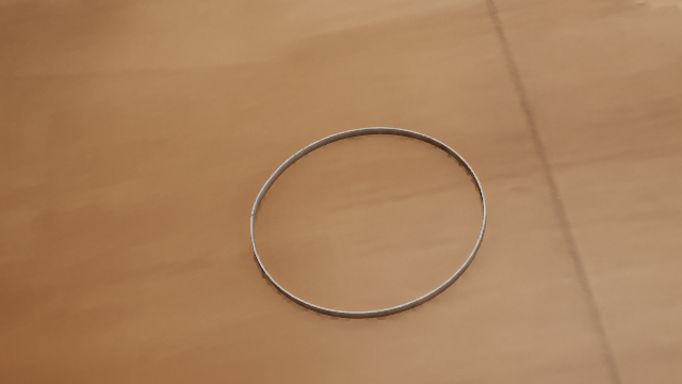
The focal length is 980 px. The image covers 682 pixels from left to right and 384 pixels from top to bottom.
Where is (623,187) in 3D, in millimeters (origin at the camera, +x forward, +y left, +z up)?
(330, -95, 2)

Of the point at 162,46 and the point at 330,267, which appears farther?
the point at 162,46

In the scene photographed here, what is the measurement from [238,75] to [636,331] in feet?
0.613

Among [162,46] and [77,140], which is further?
[162,46]

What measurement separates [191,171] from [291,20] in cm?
8.7

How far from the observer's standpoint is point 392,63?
0.386 meters

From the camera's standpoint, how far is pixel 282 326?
0.315m

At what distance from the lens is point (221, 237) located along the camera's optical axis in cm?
34.2

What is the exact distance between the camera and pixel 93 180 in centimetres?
36.9

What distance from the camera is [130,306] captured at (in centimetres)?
32.9

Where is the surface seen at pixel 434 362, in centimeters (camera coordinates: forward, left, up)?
(29.8, -2.8, -5.2)

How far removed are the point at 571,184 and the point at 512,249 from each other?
0.034m

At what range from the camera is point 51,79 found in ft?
1.347

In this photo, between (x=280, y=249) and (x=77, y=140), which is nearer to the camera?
(x=280, y=249)

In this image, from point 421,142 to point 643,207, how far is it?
0.081 meters

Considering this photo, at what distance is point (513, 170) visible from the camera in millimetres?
342

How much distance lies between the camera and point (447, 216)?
334 mm
